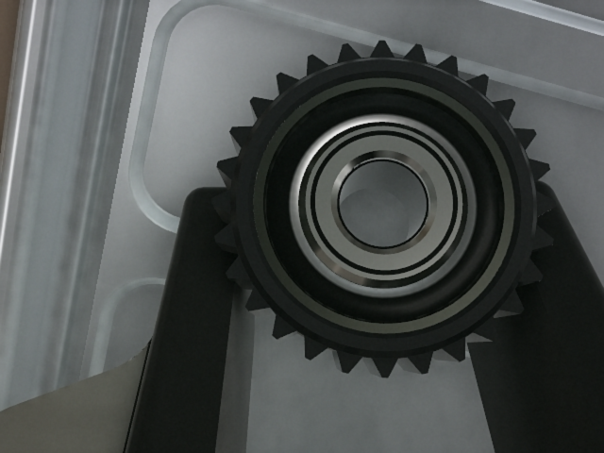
[request] Which has the larger depth value, the black bearing gear at pixel 392,109 or the spot at 144,192?
[reply] the spot at 144,192
[request] Please verify whether the lens is less than 200 millimetres from the spot at 213,114. (yes/no)
[reply] yes
[request] depth of the spot at 281,377
Give it in mm.
[reply] 115 millimetres
